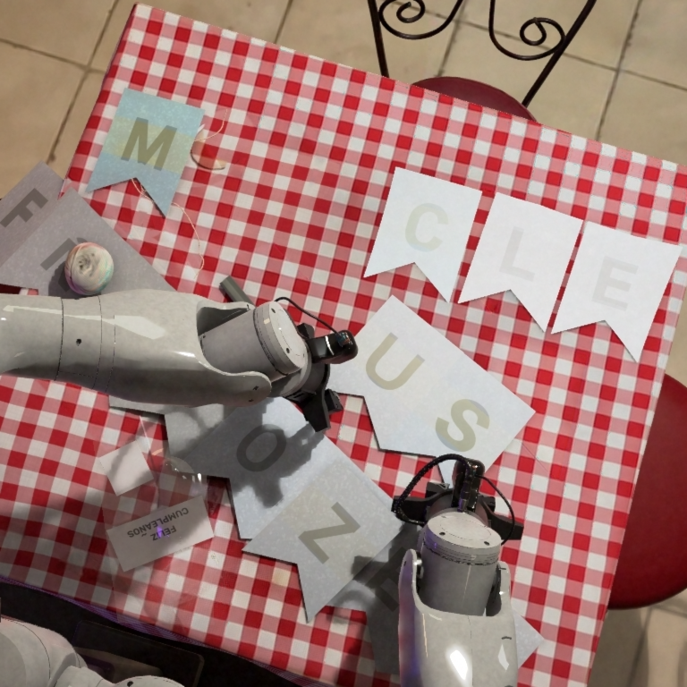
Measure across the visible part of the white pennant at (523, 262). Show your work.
Real span ≈ 11.4 cm
Edge pixels: (477, 246), (563, 276)
Apparent span = √((563 − 477)² + (276 − 246)²) = 91 px
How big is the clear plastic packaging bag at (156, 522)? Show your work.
Real span ≈ 22.2 cm
Edge pixels: (147, 440), (169, 624)
Apparent span = √((169 − 147)² + (624 − 440)²) = 185 px
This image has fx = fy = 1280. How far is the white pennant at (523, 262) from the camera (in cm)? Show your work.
Depth = focal length × real span / apparent span = 1280 × 11.4 / 91 = 160.4 cm
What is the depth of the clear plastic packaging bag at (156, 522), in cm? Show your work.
Depth = focal length × real span / apparent span = 1280 × 22.2 / 185 = 153.6 cm
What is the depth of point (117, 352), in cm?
122.7
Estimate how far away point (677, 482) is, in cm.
182.0
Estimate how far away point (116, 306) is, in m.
1.25
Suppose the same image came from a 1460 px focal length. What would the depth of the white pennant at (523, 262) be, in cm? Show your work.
Depth = focal length × real span / apparent span = 1460 × 11.4 / 91 = 182.9 cm
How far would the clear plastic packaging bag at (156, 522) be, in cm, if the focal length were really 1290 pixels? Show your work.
Depth = focal length × real span / apparent span = 1290 × 22.2 / 185 = 154.8 cm
